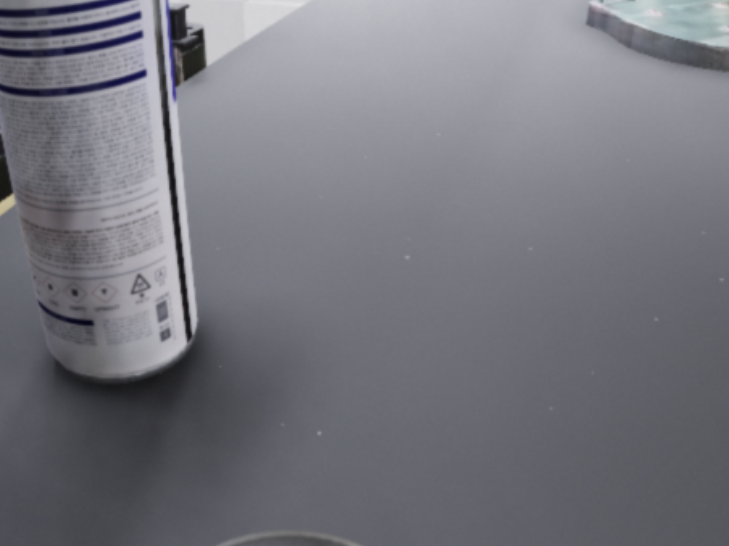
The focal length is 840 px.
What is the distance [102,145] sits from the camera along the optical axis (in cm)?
24.9

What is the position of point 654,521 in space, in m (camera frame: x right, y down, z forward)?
(0.094, 0.078, 0.253)

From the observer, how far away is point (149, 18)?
0.796 ft

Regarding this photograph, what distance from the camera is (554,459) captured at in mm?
276

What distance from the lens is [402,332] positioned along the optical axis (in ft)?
1.092

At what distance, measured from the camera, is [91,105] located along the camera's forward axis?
24.1cm

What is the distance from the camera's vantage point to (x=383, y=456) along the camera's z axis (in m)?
0.275

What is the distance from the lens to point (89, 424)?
0.925ft

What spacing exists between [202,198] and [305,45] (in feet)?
0.855

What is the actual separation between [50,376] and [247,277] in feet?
0.320

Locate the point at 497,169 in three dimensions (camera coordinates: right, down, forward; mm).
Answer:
(73, -58, 462)

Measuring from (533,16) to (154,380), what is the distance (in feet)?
1.870

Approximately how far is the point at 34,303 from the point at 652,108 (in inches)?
16.76

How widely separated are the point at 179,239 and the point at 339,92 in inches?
11.36

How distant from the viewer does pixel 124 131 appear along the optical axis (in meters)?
0.251

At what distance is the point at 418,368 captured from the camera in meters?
0.315

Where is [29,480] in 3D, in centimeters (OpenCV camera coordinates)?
(-11.1, 6.7, 25.8)
